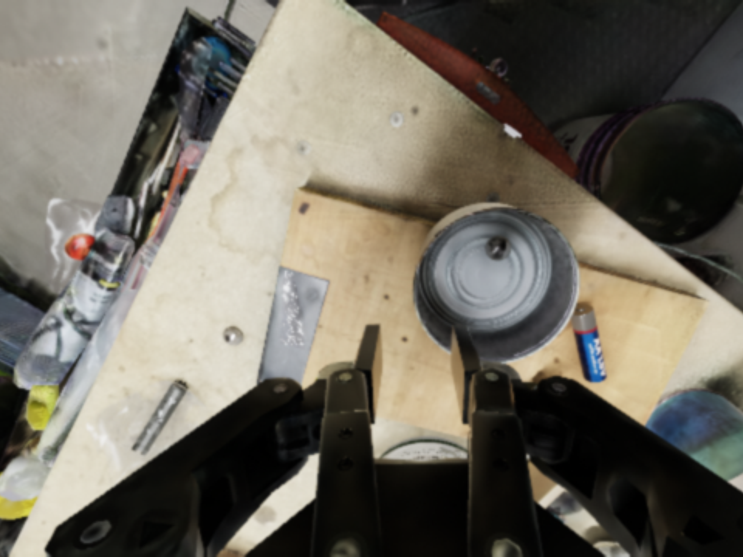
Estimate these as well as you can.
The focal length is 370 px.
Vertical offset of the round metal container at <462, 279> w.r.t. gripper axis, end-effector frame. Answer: up: 0.8 centimeters
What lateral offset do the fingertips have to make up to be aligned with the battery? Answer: right: 10.0 centimeters
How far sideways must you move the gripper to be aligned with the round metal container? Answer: right: 2.8 centimeters
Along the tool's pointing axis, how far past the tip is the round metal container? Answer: 6.7 centimeters
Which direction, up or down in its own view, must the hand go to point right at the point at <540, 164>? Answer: up
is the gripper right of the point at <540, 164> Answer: no
